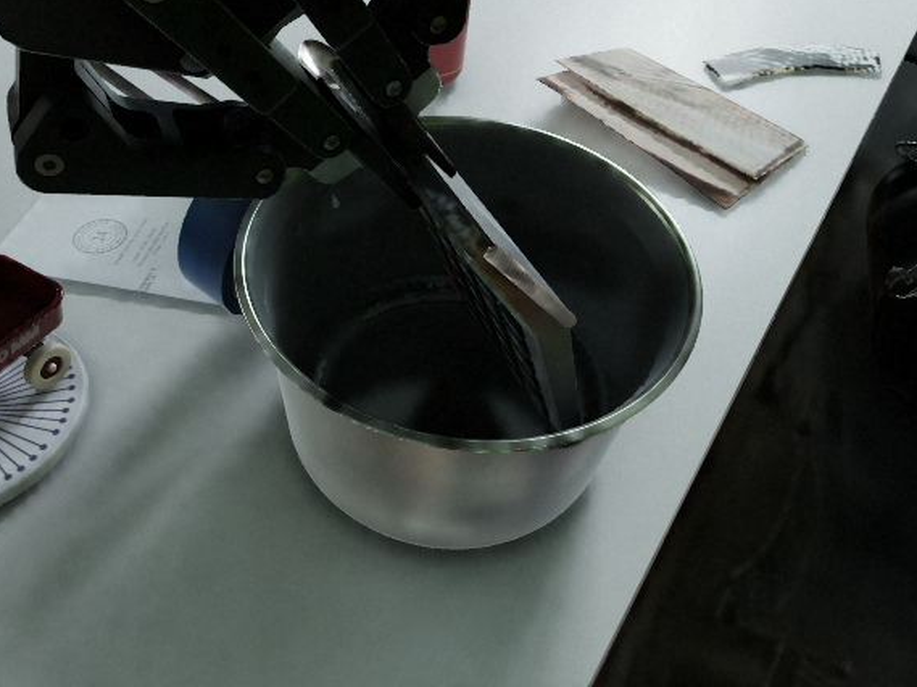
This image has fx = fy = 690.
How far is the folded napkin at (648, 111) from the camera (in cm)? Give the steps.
Actual span ≈ 17.6 cm
Edges: (554, 60), (768, 176)
Span in pixels = √((768 − 554)² + (176 − 60)²) = 243 px
Distance from the camera = focal length × actual span ÷ span in pixels = 690 × 17.6 ÷ 243 = 50.0 cm
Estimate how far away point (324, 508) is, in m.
0.295
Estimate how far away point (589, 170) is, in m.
0.307
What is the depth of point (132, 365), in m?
0.334
